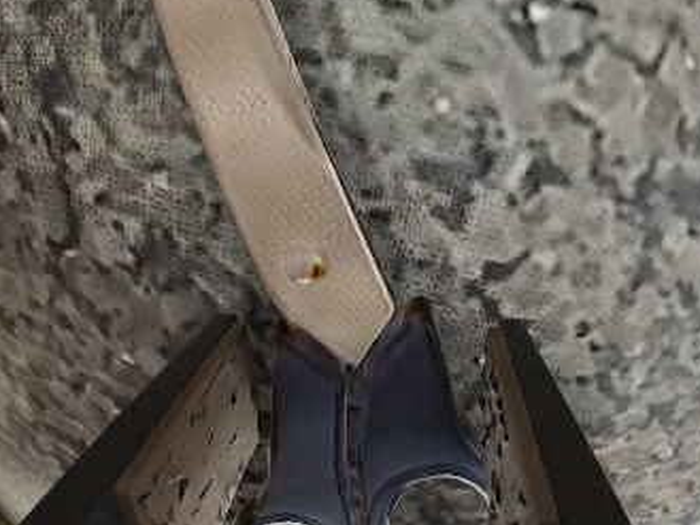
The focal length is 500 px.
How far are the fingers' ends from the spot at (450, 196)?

approx. 3.8 centimeters

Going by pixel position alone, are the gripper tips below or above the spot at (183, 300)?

below

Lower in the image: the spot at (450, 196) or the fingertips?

the fingertips

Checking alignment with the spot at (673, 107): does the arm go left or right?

right

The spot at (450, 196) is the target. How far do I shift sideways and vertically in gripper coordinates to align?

1.5 centimeters right; 3.2 centimeters up

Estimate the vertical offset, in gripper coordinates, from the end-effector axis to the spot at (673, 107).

5.0 centimeters up

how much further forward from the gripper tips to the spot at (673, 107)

approx. 1.2 centimeters

